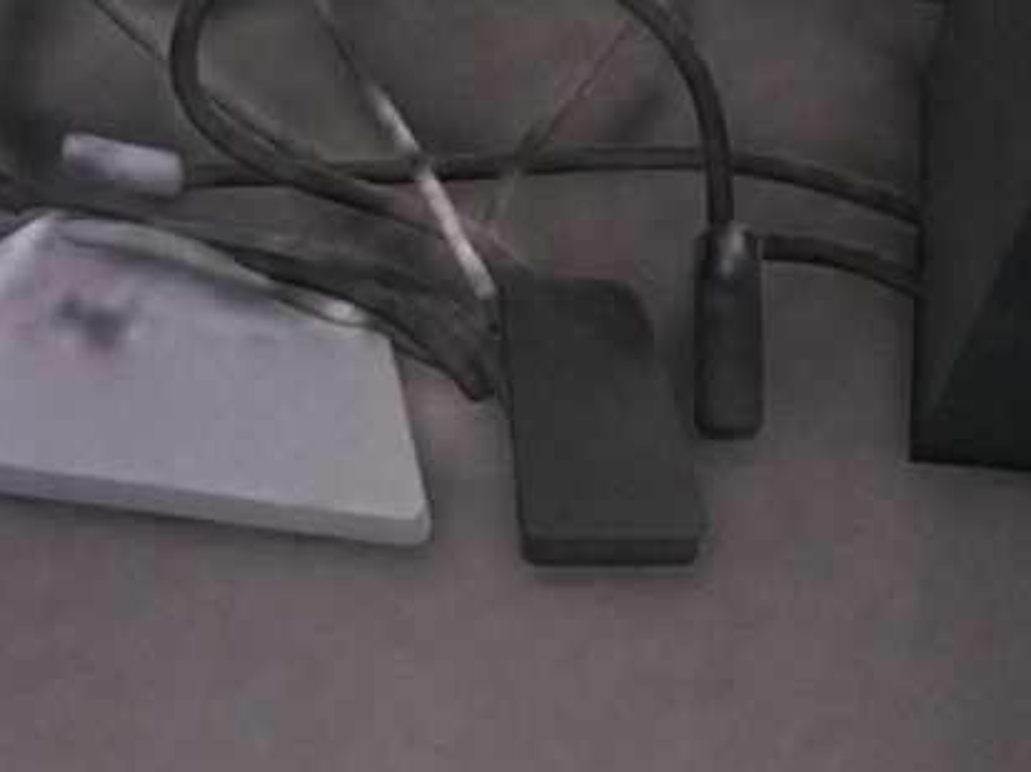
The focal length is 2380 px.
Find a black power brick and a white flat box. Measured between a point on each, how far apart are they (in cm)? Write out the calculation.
Black power brick: pixel (635, 458), depth ~ 72.4 cm
White flat box: pixel (63, 390), depth ~ 71.5 cm
Offset in the image plane ~ 17.3 cm
Depth offset = 72.4 - 71.5 = 0.9 cm
Distance = sqrt(offset in the image plane**2 + depth offset**2) = sqrt(17.3**2 + 0.9**2) = 17.3 cm
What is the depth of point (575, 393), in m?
0.730
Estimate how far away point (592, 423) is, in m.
0.727
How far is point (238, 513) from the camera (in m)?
0.724
